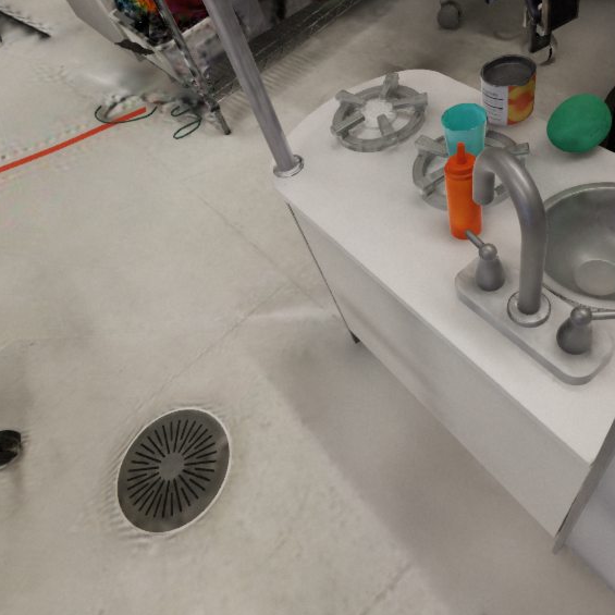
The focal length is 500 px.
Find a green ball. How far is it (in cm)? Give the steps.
Location: (567, 128)
Edge pixels: (559, 104), (599, 144)
Size in pixels = sqrt((599 - 559)**2 + (144 - 104)**2) = 57 px
Physical size ~ 6.3 cm
Depth = focal length * physical size / size in pixels = 500 * 6.3 / 57 = 55.3 cm
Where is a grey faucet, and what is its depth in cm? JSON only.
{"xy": [527, 187], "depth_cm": 36.2}
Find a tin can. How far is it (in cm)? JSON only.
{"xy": [512, 109], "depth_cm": 61.6}
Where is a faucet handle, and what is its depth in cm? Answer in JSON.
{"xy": [576, 339], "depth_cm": 41.5}
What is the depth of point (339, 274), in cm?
73.3
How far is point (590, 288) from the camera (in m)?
0.551
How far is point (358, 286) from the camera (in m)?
0.682
